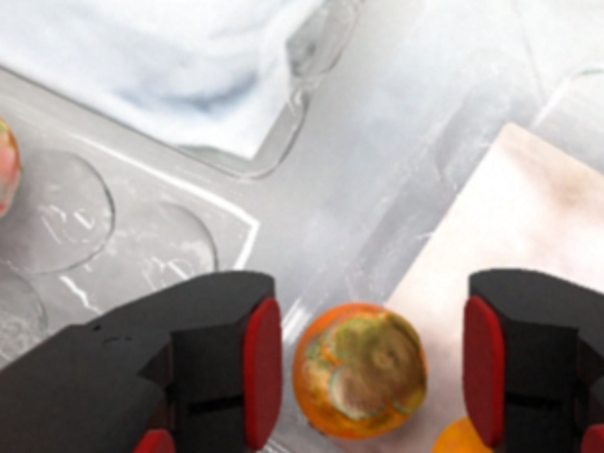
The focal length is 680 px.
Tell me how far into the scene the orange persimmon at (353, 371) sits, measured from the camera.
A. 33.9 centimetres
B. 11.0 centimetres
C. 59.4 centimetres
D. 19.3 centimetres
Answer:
D.
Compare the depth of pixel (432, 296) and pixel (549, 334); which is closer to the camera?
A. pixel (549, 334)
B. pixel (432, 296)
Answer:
A.
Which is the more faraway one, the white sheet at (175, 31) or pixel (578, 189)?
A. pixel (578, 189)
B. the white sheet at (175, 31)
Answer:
B.
